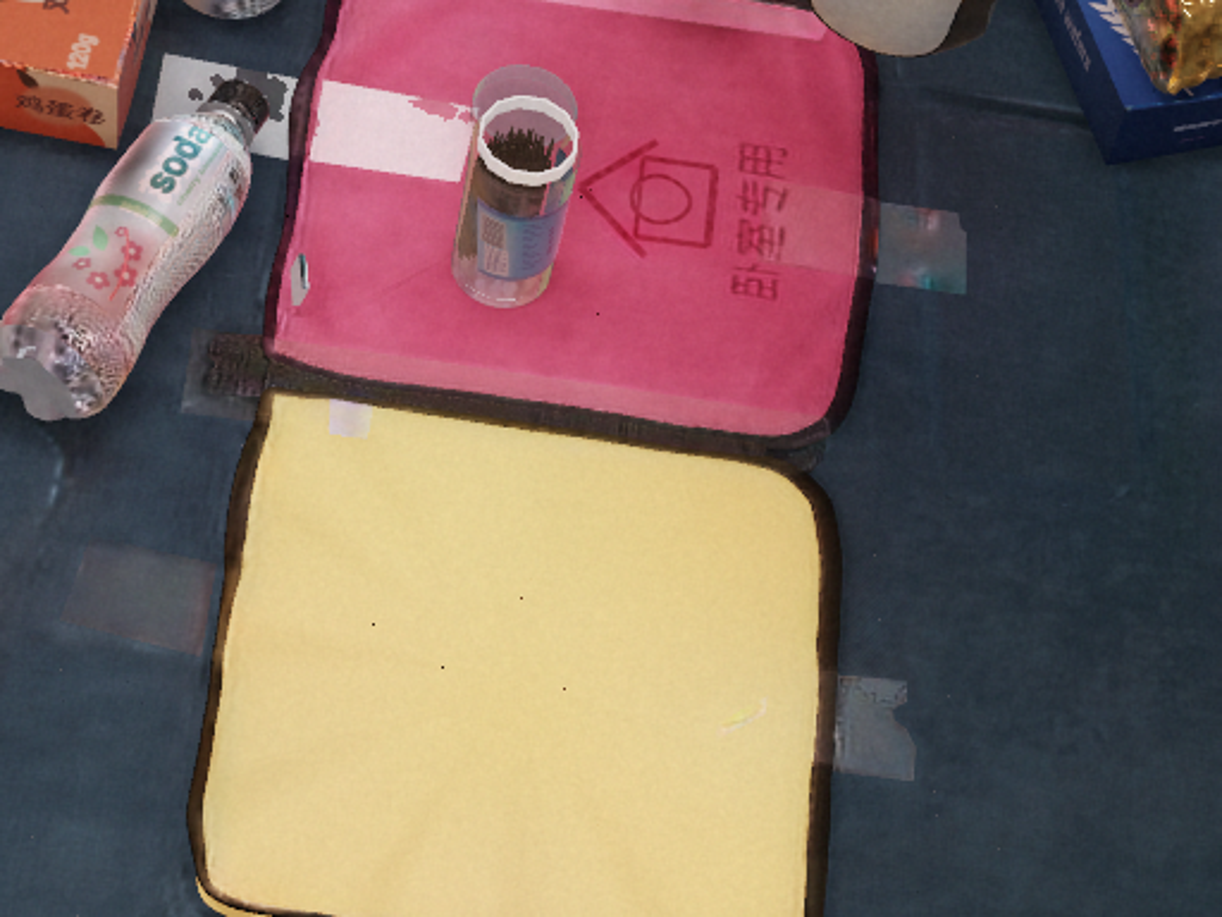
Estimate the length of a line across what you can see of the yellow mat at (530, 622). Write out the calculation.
True size ≈ 29.7 cm
Endpoints: (217, 622), (839, 622)
Apparent size = 839 − 217 = 622 px
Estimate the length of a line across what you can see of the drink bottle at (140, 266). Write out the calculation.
True size ≈ 5.6 cm
Endpoints: (80, 224), (176, 291)
Apparent size = √((176 − 80)² + (291 − 224)²) = 117 px
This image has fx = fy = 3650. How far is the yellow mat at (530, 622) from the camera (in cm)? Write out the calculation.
Distance = focal length × true size ÷ apparent size = 3650 × 29.7 ÷ 622 = 174.3 cm
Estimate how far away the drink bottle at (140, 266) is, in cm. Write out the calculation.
Distance = focal length × true size ÷ apparent size = 3650 × 5.6 ÷ 117 = 174.7 cm
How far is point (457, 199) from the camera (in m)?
1.860
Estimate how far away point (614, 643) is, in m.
1.731
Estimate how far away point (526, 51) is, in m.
1.920
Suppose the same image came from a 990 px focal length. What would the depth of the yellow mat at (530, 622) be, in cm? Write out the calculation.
Distance = focal length × true size ÷ apparent size = 990 × 29.7 ÷ 622 = 47.3 cm
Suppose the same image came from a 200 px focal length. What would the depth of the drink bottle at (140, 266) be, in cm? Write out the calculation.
Distance = focal length × true size ÷ apparent size = 200 × 5.6 ÷ 117 = 9.6 cm
